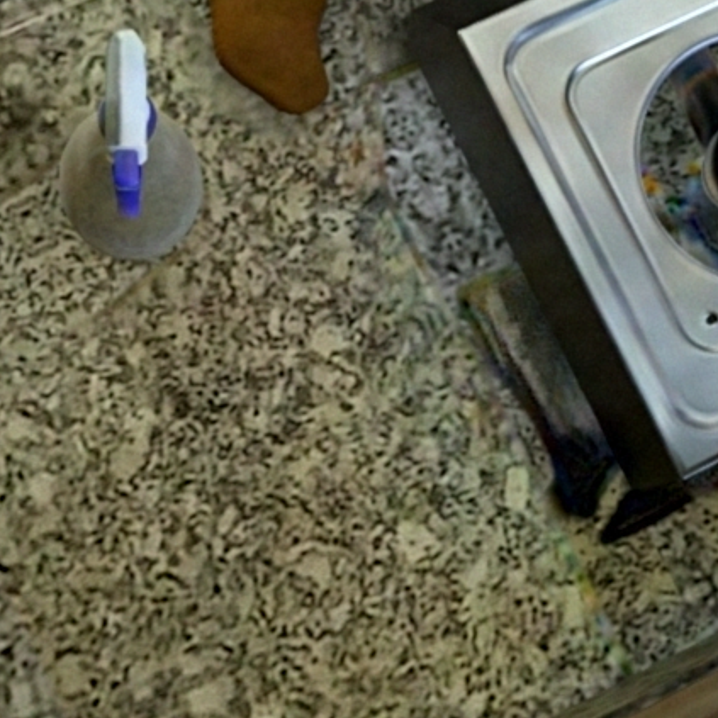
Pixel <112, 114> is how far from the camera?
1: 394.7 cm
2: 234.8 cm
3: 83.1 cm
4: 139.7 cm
3
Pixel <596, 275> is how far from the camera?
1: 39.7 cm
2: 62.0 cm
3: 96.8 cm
3
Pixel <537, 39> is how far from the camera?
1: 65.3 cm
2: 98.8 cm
2
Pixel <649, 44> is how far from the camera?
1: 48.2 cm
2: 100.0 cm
2
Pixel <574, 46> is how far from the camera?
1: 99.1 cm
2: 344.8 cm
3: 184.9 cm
1
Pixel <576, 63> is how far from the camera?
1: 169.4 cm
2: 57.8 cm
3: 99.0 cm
3
